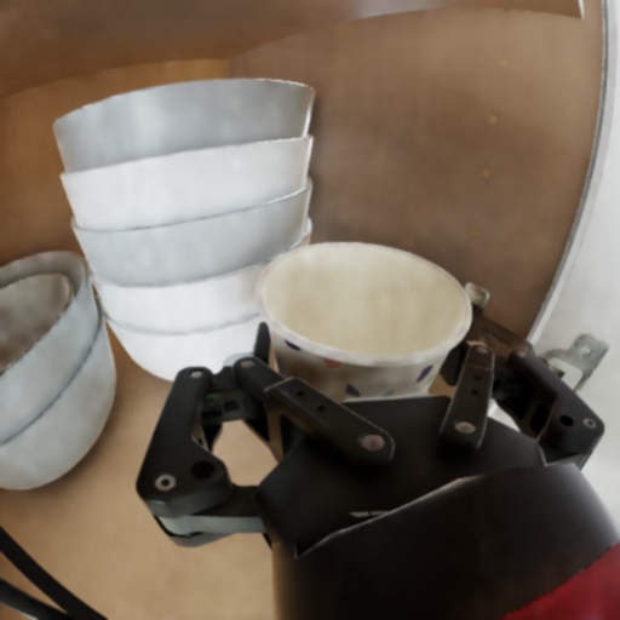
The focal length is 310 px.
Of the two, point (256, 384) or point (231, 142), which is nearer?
point (256, 384)

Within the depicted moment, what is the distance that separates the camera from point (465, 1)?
81 millimetres

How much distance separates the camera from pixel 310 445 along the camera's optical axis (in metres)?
0.077

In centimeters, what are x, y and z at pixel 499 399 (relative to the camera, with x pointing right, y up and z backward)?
(8.4, -3.9, -11.5)

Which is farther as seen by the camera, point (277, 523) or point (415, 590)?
point (277, 523)

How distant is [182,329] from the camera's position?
17.0 cm

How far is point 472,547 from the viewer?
0.027 meters

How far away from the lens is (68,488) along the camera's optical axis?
0.448 ft

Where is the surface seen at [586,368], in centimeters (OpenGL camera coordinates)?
(14.6, -3.1, -11.5)

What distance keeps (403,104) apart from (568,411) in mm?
172

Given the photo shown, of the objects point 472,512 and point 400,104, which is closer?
point 472,512

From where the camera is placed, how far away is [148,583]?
10.2 centimetres

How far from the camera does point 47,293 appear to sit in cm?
19.0

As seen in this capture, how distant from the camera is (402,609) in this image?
22 millimetres

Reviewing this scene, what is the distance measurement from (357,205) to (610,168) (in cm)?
16.1

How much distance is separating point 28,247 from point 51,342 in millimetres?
185

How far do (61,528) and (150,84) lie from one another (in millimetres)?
367
